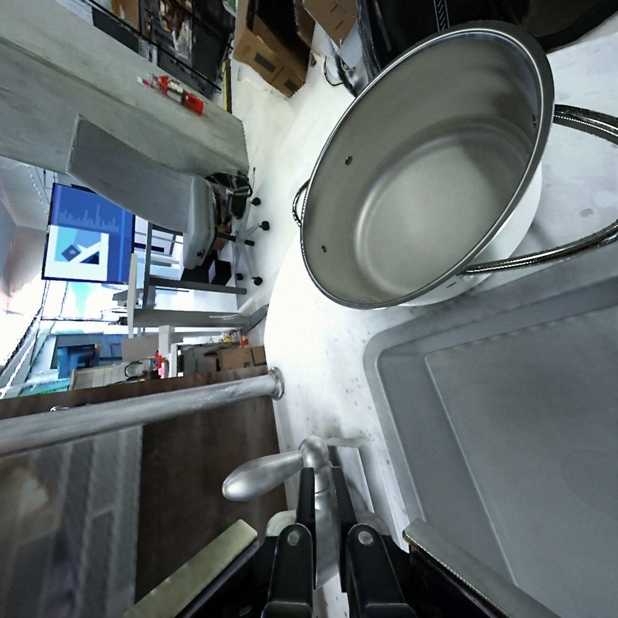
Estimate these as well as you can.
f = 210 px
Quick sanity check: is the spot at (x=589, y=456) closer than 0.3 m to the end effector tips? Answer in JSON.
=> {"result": true}
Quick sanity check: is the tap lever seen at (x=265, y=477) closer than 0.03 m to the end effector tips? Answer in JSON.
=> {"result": false}
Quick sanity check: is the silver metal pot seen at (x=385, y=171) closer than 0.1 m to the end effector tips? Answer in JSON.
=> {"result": false}
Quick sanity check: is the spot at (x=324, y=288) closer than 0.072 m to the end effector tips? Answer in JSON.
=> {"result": false}
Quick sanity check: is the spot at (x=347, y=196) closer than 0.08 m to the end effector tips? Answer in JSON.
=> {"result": false}
